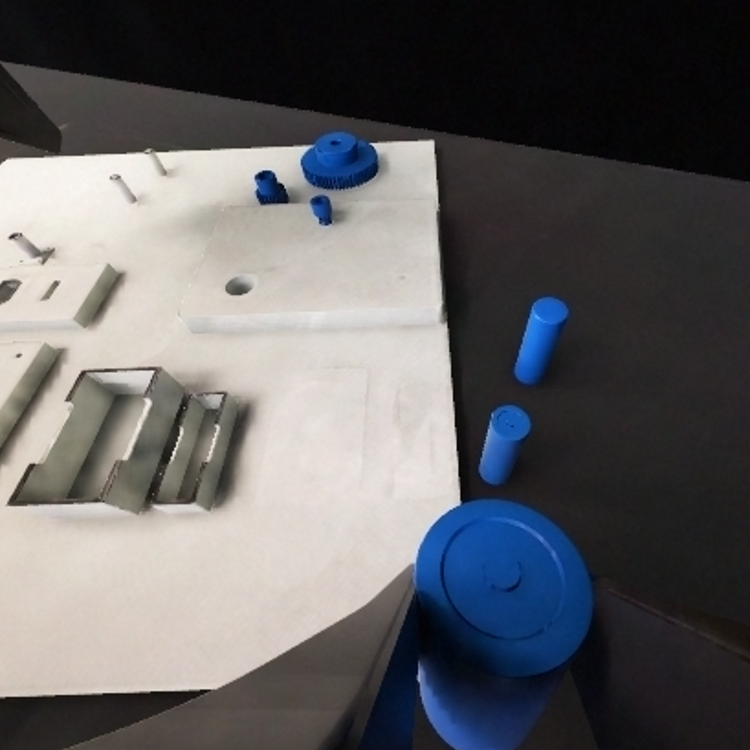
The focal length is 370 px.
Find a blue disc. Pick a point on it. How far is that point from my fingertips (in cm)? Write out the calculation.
Where the fingertips would meet: at (480, 578), depth ~ 9.3 cm
Blue disc: at (340, 151), depth ~ 28.7 cm
Ahead = object depth - fingertip depth = 28.7 - 9.3 = 19.4 cm
Right of the fingertips ~ -8.2 cm
Down from the fingertips ~ -23.0 cm
Straight-line distance = sqrt(ahead**2 + right**2 + down**2) = sqrt(19.4**2 + (-8.2)**2 + (-23.0)**2) = 31.2 cm
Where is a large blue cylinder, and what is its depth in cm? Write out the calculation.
Pixel: (507, 604)
Opposite edges: (418, 631), (591, 624)
Size in pixels = sqrt((591 - 418)**2 + (631 - 624)**2) = 173 px
Actual size ~ 3.1 cm
Depth = focal length * actual size / size in pixels = 370 * 3.1 / 173 = 6.6 cm
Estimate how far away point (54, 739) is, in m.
0.131
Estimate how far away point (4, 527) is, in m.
0.164
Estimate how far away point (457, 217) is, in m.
0.285
